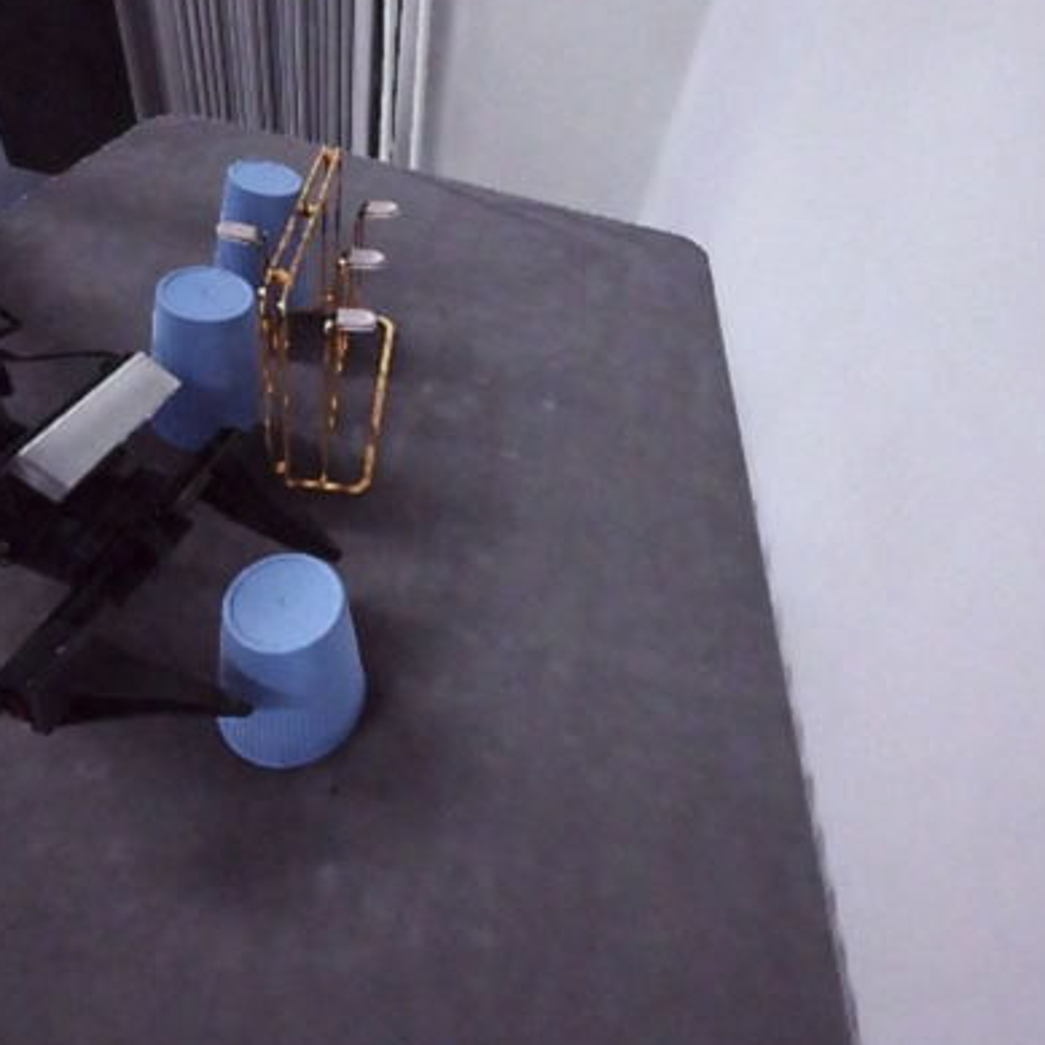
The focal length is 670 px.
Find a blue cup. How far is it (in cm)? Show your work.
Location: (264, 619)
Edge pixels: (220, 658), (359, 662)
Size in the image = √((359 − 220)² + (662 − 658)²) = 139 px
Physical size ≈ 7.2 cm
Depth = focal length × physical size ÷ size in the image = 670 × 7.2 ÷ 139 = 34.7 cm
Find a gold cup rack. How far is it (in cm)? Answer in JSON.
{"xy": [245, 237], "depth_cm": 48.4}
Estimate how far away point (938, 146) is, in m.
0.456
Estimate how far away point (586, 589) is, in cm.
50.6
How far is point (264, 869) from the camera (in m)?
0.342
